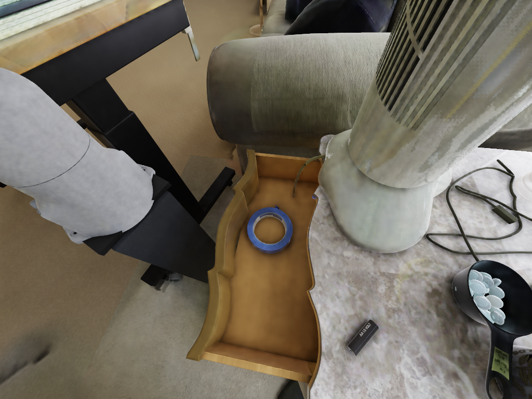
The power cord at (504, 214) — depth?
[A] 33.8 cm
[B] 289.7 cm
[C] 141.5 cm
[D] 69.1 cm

[A] 33.8 cm

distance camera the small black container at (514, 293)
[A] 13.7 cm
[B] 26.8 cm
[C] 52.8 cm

[B] 26.8 cm

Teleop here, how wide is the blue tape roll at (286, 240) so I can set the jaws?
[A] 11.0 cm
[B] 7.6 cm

[A] 11.0 cm

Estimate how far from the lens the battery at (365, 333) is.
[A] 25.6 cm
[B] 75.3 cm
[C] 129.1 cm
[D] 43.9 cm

[A] 25.6 cm

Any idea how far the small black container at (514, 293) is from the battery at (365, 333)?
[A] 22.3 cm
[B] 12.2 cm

[A] 22.3 cm

